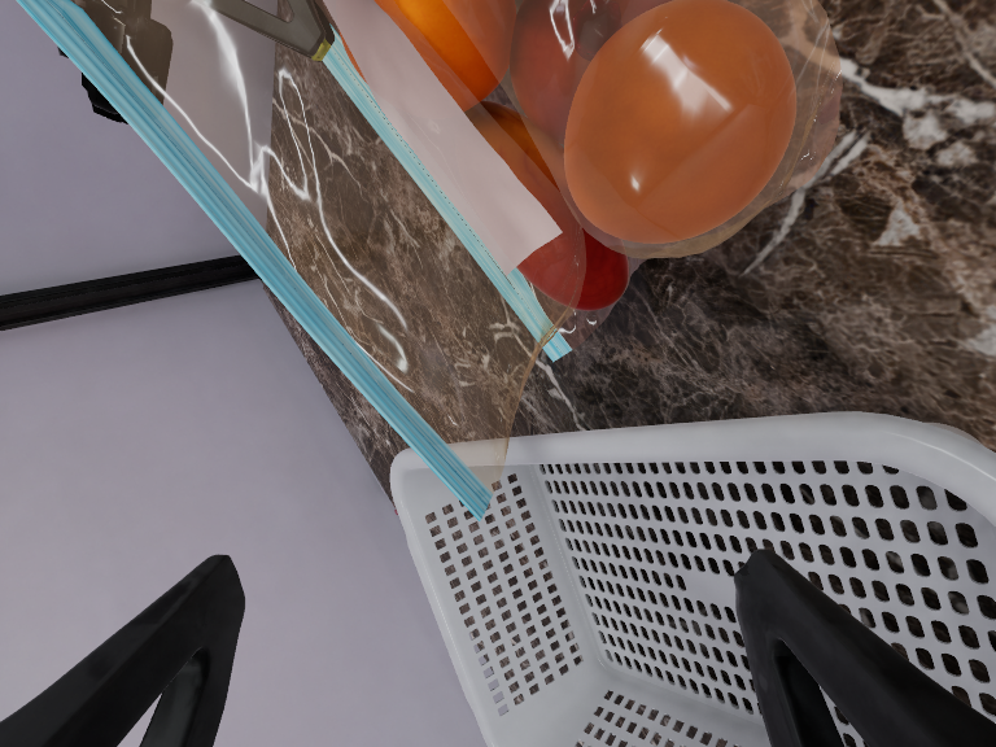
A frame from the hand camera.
1. What distance is the grey plastic basket seen at [947, 454] from the camera at?
It's about 5.0 in away.
2. Fingertips to pixel [638, 309], what's the distance?
Distance is 9.3 in.
3. Quick sanity check: is pixel [703, 509] closer than 20 in to the end effector tips? (Y/N)
Y
4. The gripper must shift which way to line up with the grey plastic basket seen at [947, 454], left or right?
My answer: right.
5. Forward gap along the approach axis between gripper tips and pixel [924, 391]?
Roughly 4.5 in.
6. Which way should I jog the tool to line it up with pixel [924, 391], left or right?
Pixel [924, 391]? right.
